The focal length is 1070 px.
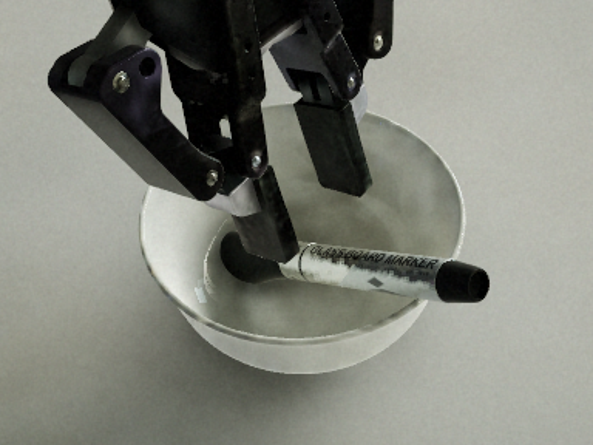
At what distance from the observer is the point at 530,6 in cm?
60.6

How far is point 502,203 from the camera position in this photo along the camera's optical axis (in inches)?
19.85

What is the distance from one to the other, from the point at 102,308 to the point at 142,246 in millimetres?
74

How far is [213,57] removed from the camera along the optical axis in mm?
328

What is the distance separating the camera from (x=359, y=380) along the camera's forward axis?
43.8 centimetres

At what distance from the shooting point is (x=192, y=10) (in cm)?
31.5

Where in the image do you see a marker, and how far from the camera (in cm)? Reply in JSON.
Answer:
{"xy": [456, 286], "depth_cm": 35.7}

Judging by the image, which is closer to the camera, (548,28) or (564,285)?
(564,285)

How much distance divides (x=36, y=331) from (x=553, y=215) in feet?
0.788

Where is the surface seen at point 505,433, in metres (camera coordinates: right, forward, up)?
(0.082, 0.420, -0.082)

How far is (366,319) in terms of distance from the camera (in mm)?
438

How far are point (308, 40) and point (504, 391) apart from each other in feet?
0.559

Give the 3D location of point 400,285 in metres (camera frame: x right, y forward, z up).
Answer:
(0.036, 0.376, -0.022)

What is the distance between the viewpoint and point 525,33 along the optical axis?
59.0cm

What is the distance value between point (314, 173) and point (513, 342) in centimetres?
11.1

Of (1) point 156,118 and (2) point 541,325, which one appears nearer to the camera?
(1) point 156,118

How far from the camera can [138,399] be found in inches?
17.03

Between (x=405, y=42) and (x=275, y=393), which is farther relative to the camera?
(x=405, y=42)
